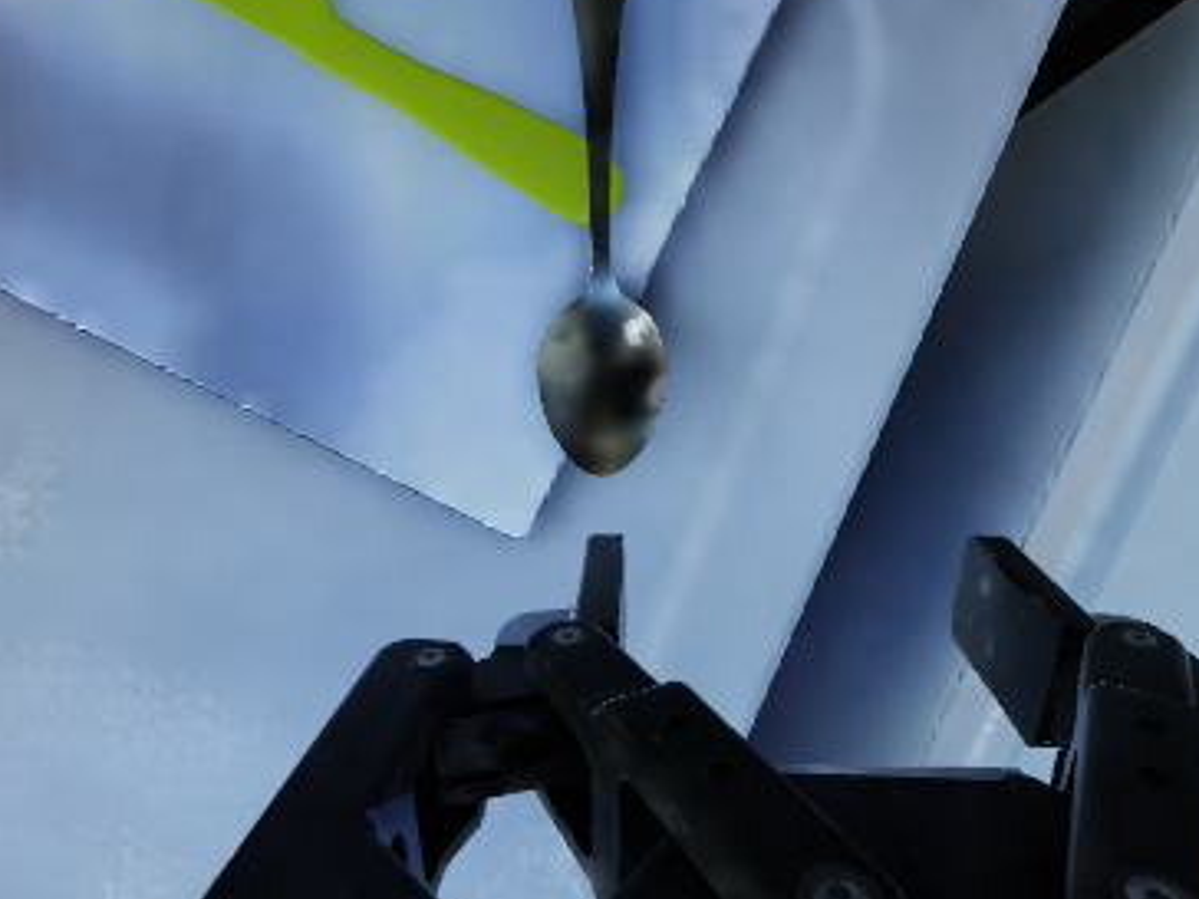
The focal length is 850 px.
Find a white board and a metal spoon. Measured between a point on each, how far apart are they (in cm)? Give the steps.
White board: pixel (331, 324), depth: about 24.7 cm
Metal spoon: pixel (620, 396), depth: about 24.2 cm
Offset across the image: about 8.7 cm
Depth offset = 24.7 - 24.2 = 0.5 cm
Distance = sqrt(offset across the image^2 + depth offset^2) = sqrt(8.7^2 + 0.5^2) = 8.7 cm
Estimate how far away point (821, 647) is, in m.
0.43
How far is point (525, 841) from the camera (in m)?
0.28
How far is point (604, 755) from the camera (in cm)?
9.8
